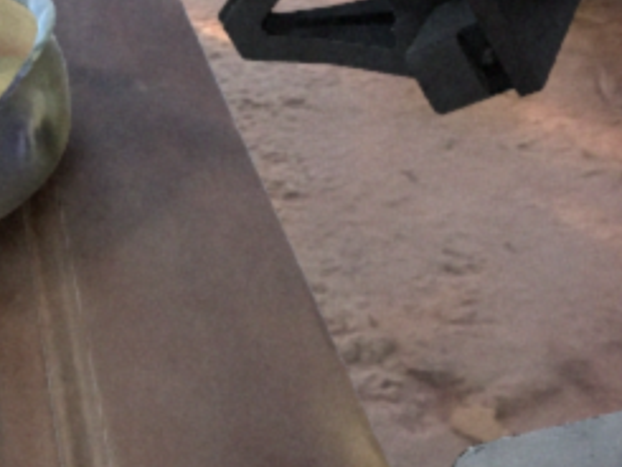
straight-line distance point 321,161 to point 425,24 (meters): 1.42
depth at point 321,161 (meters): 1.70
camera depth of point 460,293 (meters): 1.46
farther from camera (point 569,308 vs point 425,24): point 569,308
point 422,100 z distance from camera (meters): 1.83
